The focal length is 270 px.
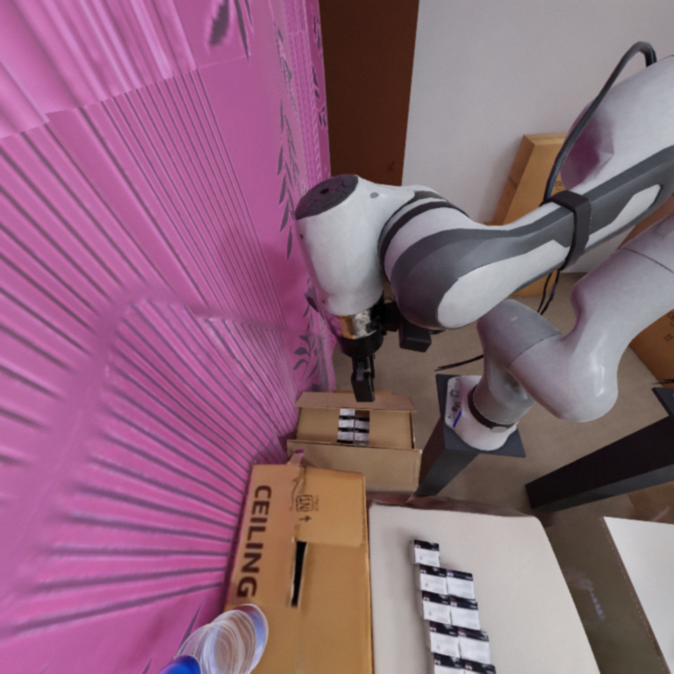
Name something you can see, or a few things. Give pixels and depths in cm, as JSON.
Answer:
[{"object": "clear bottle", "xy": [223, 655], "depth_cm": 22.9}]

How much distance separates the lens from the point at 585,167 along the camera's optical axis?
25.0 cm

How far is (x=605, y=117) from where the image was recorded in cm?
24.4

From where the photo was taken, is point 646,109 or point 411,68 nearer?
point 646,109

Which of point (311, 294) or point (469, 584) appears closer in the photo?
point (311, 294)

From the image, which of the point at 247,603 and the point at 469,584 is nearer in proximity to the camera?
the point at 247,603

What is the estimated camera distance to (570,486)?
1.16 metres

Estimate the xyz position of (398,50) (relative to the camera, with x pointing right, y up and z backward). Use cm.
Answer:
(34.6, 160.2, -151.1)

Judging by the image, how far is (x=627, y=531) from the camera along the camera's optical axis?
2.474ft

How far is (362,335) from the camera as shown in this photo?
1.173 ft

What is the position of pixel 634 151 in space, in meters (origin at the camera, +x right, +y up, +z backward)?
(0.239, 0.149, -0.217)

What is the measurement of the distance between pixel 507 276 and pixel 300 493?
42.0cm

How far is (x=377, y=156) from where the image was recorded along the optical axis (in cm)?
191.1

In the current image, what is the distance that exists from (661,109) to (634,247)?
245 millimetres

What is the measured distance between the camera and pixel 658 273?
1.207ft

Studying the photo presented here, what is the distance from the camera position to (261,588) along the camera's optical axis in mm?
364

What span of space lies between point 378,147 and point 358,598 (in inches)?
88.87

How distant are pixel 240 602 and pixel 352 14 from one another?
2312mm
